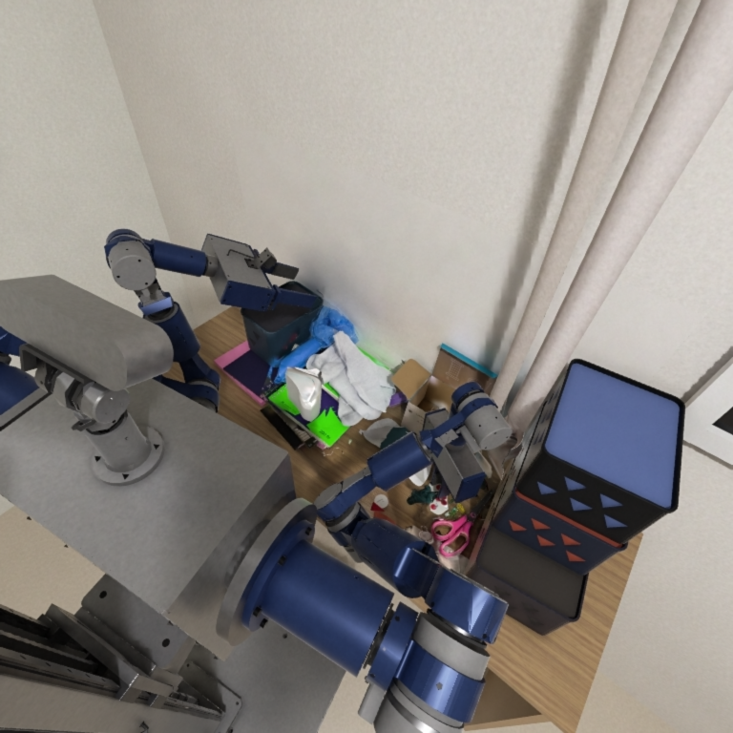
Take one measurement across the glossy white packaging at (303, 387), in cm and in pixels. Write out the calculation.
Real size ≈ 11.6 cm
Endpoints: (303, 369), (303, 418)
Size in the image = 418 − 369 = 49 px
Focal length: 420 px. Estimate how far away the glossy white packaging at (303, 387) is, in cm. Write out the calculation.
Distance = focal length × real size / size in the image = 420 × 11.6 / 49 = 99.4 cm
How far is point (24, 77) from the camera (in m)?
1.03
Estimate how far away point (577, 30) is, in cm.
51.1
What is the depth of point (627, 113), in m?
0.43
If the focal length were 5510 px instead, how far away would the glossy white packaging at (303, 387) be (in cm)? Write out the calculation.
Distance = focal length × real size / size in the image = 5510 × 11.6 / 49 = 1304.4 cm
